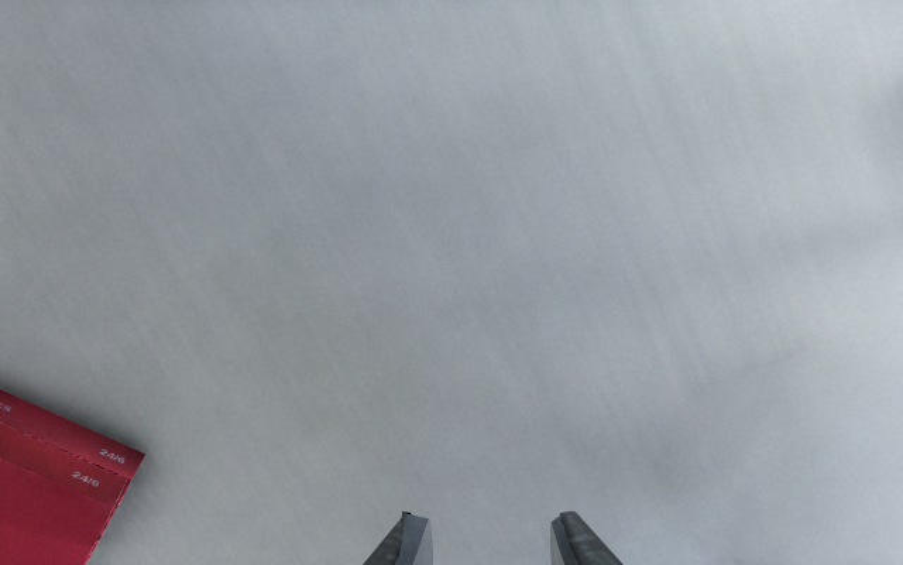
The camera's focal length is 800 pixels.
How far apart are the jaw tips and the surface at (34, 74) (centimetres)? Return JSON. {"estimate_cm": 19.2}
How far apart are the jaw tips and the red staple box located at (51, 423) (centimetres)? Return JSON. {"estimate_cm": 18.2}
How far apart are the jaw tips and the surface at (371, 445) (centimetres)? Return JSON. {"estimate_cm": 14.3}
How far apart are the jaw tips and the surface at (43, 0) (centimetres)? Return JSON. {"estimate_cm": 19.7}
